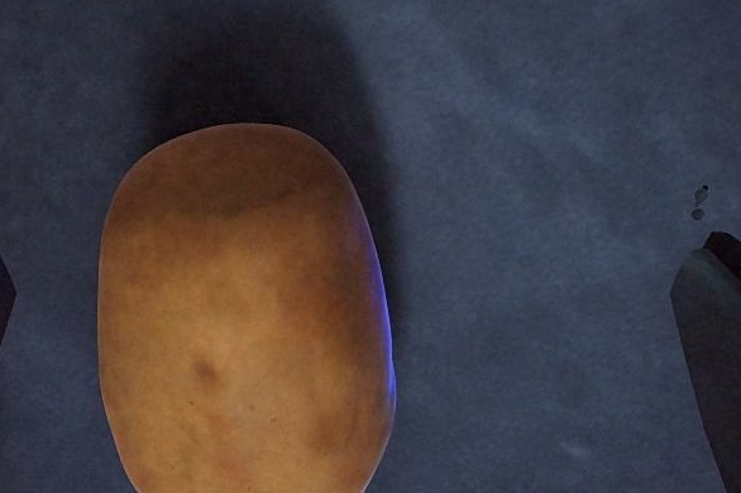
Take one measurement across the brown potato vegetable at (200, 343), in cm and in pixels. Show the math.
Physical size: about 5.3 cm
Edge pixels: (98, 353), (390, 326)
Apparent size = sqrt((390 - 98)^2 + (353 - 326)^2) = 293 px
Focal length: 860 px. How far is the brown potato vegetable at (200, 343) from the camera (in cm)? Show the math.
Distance = focal length * physical size / apparent size = 860 * 5.3 / 293 = 15.6 cm
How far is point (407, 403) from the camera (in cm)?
21.1
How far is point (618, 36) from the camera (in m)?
0.166
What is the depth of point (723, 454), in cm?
9.1
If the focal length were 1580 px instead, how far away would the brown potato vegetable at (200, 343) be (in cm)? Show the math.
Distance = focal length * physical size / apparent size = 1580 * 5.3 / 293 = 28.6 cm
